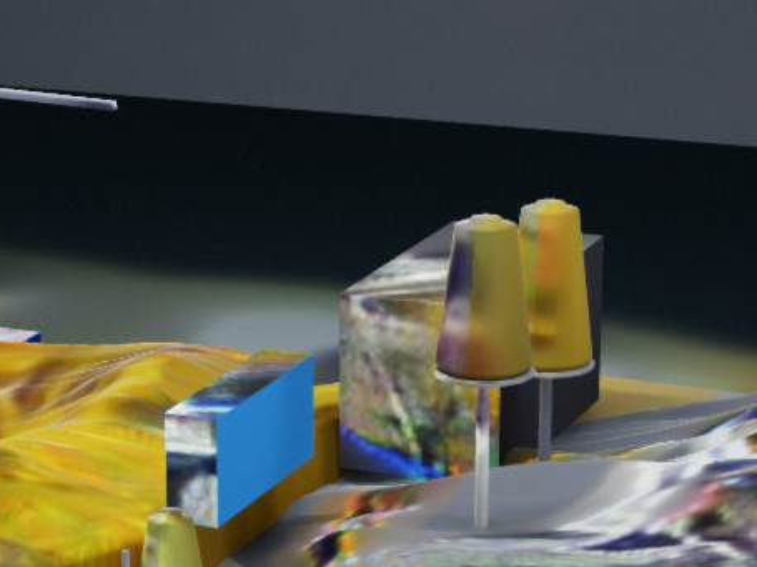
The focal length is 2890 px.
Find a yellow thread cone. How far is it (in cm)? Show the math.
Position in the image: (519, 321)
Edge pixels: (501, 218), (516, 377)
Size in pixels = sqrt((516 - 501)^2 + (377 - 218)^2) = 160 px
Physical size: about 16.9 cm
Depth = focal length * physical size / size in pixels = 2890 * 16.9 / 160 = 305.3 cm
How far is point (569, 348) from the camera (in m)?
3.233
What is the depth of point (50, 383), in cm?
369.6
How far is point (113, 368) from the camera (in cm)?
357.5
